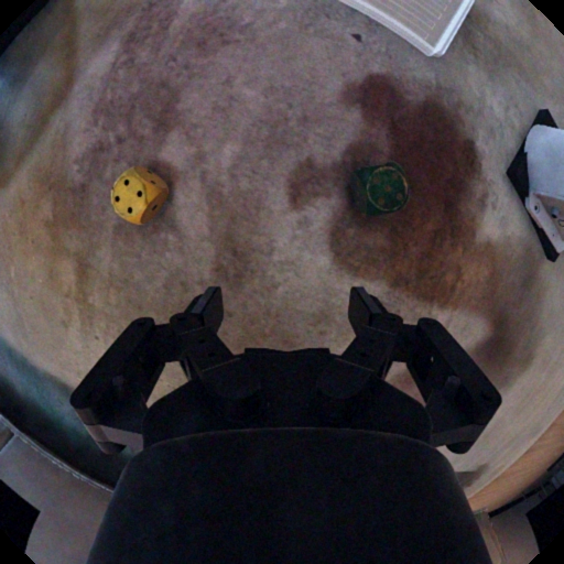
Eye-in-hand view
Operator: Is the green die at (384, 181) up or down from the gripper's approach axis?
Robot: The gripper should go up.
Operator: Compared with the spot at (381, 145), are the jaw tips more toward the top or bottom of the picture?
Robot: The jaw tips are closer to the bottom edge than the spot at (381, 145).
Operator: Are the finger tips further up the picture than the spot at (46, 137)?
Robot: No.
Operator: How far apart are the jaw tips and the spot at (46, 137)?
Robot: Approximately 431 mm.
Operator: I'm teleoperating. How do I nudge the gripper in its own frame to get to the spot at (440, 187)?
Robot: It's 193 mm to the right, 81 mm up and 147 mm forward in the gripper's frame.
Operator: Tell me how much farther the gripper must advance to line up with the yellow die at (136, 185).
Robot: It's 97 mm.
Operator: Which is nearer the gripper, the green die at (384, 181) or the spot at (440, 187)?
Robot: The green die at (384, 181) is the closer one.
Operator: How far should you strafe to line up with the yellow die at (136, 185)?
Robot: Around 151 mm to the left.
